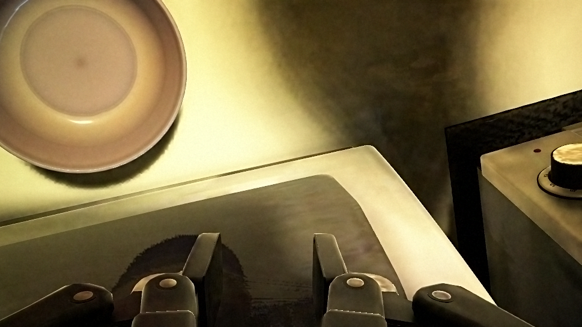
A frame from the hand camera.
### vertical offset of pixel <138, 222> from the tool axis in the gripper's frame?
It's 3.1 centimeters down in the gripper's frame.

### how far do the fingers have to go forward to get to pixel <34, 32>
Around 14.5 centimeters to go.

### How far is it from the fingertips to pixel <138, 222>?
Around 16.3 centimeters, I'd say.

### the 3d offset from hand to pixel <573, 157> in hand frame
17.8 centimeters to the right, 1.0 centimeters up and 13.4 centimeters forward.

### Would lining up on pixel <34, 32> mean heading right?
No

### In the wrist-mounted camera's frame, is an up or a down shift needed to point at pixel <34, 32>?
It's up.

